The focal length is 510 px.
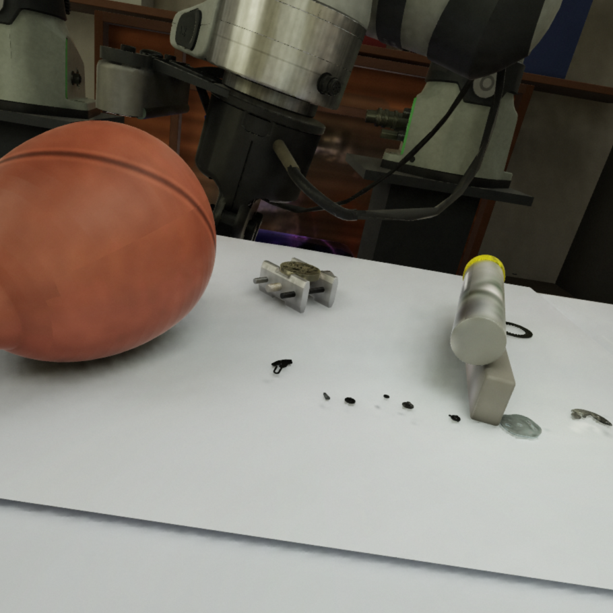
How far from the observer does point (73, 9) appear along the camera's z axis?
1636 millimetres

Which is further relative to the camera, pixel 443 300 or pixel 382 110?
pixel 382 110

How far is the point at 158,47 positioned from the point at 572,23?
1158 millimetres

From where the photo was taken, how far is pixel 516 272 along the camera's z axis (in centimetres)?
206.0

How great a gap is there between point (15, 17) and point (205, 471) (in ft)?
2.390

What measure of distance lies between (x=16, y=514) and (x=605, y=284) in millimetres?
2001

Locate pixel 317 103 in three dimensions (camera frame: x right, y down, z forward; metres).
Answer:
(0.006, -0.118, 0.309)

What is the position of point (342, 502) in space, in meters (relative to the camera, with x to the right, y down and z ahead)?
(0.007, 0.041, 0.103)

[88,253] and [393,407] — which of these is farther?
[393,407]

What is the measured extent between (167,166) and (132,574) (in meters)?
0.094

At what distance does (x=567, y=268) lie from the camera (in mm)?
2020

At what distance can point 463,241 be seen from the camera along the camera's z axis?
780mm

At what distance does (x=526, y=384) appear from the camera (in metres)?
0.174

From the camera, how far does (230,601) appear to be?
0.079m

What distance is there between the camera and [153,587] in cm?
7.9

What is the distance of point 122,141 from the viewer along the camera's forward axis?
124 millimetres

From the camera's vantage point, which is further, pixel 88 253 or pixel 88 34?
pixel 88 34
